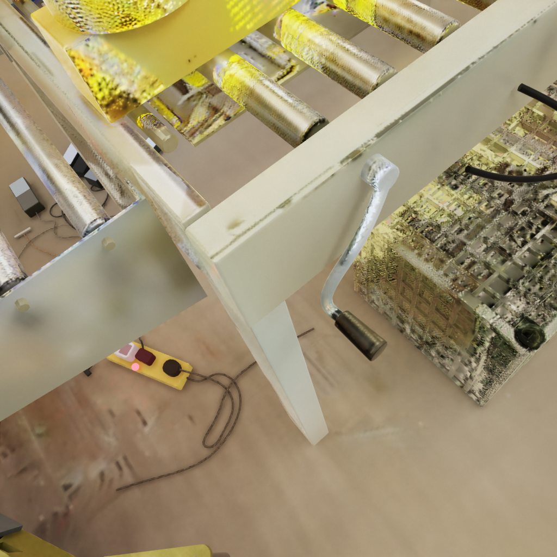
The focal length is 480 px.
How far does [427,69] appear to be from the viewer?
0.361m

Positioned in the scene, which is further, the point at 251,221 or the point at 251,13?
the point at 251,13

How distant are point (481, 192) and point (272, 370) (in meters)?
0.475

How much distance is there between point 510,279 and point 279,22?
480 mm

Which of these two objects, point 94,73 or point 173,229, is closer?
point 94,73

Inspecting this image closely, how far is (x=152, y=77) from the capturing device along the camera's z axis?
0.381 metres

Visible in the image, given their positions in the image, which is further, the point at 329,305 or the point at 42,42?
the point at 42,42

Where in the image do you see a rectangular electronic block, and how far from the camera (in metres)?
(26, 192), 1.316 metres

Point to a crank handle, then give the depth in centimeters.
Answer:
[351, 325], 39.7 centimeters

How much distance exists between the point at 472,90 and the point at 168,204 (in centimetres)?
25.2

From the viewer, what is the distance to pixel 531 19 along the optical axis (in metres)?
0.369

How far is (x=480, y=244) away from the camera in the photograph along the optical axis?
0.758 metres

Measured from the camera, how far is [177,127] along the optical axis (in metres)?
0.563

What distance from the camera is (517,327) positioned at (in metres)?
0.685

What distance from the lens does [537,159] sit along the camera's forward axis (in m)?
0.818

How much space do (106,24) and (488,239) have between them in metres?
0.599

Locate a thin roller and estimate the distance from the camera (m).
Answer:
(79, 195), 0.352 m

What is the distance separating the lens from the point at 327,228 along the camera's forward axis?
1.220 feet

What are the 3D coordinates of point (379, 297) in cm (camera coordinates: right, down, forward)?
(20.2, 3.7, 95.2)

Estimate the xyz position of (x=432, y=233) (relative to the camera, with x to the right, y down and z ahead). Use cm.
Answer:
(25.1, -7.4, 78.1)
